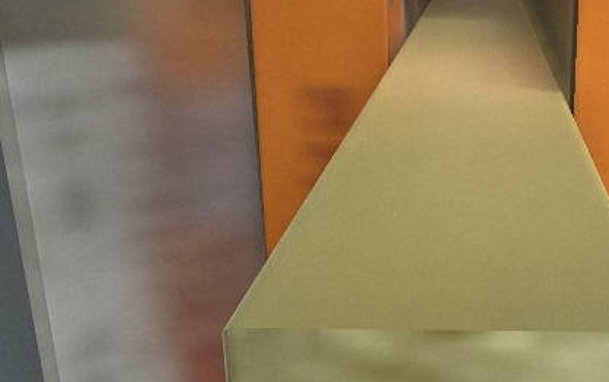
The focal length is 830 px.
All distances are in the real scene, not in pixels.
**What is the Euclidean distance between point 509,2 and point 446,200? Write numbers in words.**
Seven inches.

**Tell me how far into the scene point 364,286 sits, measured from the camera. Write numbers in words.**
Two inches.

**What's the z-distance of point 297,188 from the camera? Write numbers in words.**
Seven inches.

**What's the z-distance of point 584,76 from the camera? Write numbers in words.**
Four inches.

